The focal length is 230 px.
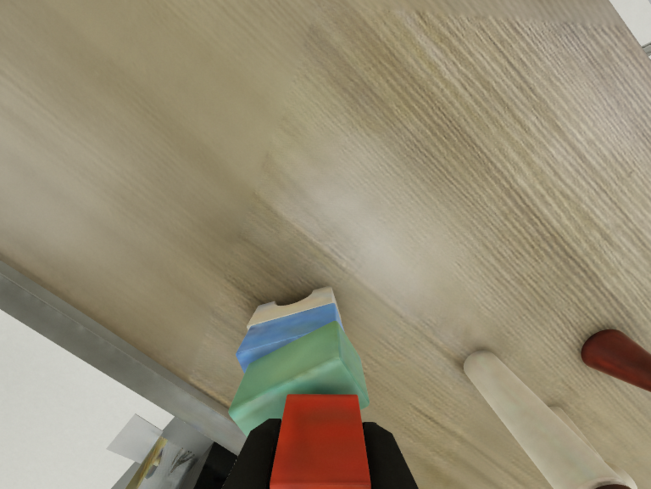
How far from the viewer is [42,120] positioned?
0.154 m

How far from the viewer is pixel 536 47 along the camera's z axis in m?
0.145

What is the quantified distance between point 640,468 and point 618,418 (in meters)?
0.075

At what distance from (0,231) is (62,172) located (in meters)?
0.071

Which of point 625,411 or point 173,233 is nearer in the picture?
point 173,233

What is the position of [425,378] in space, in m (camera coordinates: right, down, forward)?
(0.089, 0.118, 0.203)

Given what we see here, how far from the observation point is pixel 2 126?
154 millimetres

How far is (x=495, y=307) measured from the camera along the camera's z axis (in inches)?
7.35

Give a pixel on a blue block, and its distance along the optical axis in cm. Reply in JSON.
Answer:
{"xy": [297, 323], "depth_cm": 14.1}

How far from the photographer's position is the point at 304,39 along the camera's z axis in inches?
5.64

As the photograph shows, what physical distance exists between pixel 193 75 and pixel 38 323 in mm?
235

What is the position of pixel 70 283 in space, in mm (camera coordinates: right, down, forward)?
(-201, 30, 181)

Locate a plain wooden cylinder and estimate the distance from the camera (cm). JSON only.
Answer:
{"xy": [565, 458], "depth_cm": 12.0}

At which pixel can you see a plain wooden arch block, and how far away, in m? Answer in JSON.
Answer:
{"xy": [273, 312], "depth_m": 0.164}

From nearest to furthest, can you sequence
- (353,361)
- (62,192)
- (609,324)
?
1. (353,361)
2. (62,192)
3. (609,324)

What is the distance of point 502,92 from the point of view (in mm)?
150

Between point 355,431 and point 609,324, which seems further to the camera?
point 609,324

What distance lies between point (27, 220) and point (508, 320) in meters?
0.381

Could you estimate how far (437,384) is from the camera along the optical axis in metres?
0.204

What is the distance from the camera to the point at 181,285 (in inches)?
7.14
